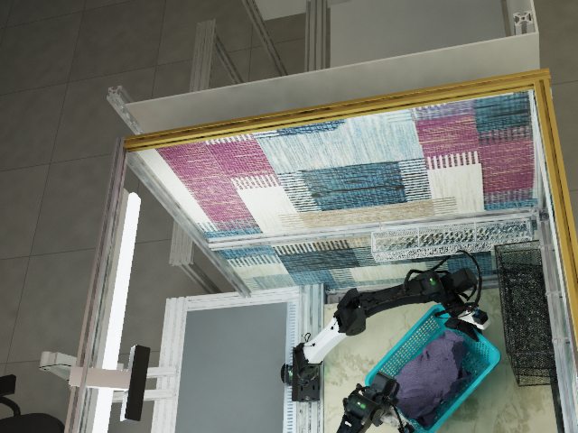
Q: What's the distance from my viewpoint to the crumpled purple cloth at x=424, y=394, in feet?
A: approx. 7.5 ft
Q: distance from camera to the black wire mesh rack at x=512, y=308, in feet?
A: approx. 7.1 ft
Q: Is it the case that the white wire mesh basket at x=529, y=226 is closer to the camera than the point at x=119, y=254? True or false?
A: false
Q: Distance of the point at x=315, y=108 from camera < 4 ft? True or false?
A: false
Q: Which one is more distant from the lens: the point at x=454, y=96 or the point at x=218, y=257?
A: the point at x=218, y=257
